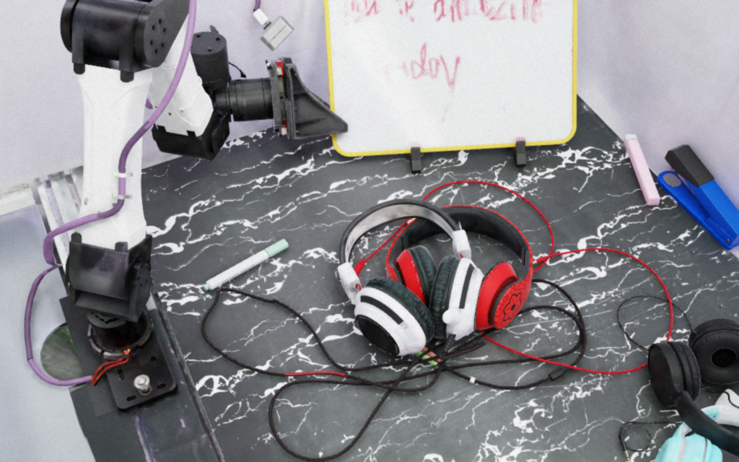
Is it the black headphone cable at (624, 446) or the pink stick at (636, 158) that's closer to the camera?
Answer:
Closer: the black headphone cable
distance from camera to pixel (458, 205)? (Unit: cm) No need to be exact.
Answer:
It's about 112 cm away.
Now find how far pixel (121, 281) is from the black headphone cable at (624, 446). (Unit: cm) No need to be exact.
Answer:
Looks like 58 cm.
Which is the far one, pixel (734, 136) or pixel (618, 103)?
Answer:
Pixel (618, 103) is the farther one.
